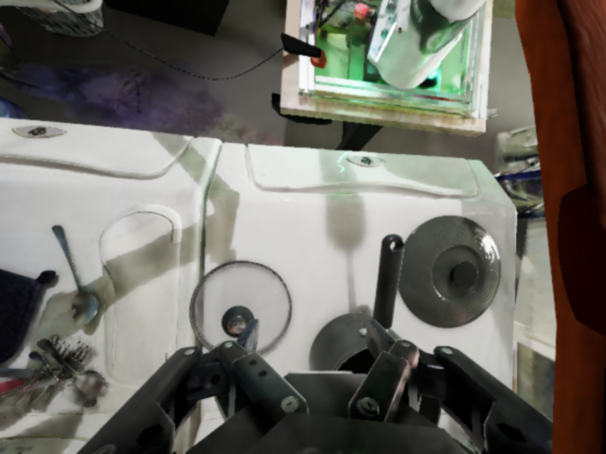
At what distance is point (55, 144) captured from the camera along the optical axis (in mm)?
353

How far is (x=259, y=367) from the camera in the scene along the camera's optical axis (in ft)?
0.250

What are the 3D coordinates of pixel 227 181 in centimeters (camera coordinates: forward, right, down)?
(36.8, -15.3, -9.4)

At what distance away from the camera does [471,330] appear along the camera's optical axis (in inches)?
15.85

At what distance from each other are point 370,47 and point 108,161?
0.625 meters

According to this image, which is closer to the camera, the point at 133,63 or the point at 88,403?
the point at 88,403

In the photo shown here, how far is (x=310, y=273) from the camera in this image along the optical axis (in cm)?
36.7

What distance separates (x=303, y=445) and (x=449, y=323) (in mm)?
505

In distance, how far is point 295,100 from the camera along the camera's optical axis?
0.490 metres

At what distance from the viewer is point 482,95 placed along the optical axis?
0.540 meters

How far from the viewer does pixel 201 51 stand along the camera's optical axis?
3.899 ft

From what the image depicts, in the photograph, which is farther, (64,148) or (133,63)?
(133,63)

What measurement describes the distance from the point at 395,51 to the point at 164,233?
607 mm

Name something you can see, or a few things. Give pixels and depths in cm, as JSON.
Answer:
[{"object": "spoon", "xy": [92, 381], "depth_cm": 32.3}, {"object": "machine lid", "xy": [147, 260], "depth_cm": 32.4}, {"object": "black round pan lid", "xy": [463, 285], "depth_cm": 35.8}, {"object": "white machine panel", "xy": [284, 162], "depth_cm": 40.8}]

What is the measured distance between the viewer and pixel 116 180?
336 millimetres

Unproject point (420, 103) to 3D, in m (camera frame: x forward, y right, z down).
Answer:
(0.485, 0.316, -0.331)

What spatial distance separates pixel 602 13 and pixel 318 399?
99mm
